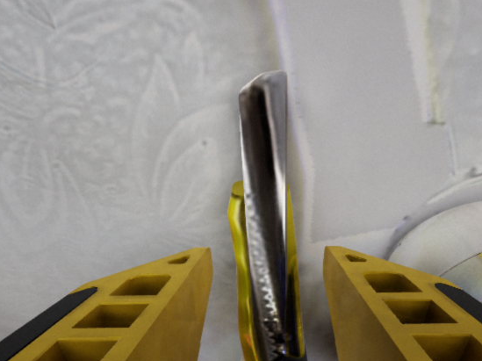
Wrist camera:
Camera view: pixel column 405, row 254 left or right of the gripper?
right
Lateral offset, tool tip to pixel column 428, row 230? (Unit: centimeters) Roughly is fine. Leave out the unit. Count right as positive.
6
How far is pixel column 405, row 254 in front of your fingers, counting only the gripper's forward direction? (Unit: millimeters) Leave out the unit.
7
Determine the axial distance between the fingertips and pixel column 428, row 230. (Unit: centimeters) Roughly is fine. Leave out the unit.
1
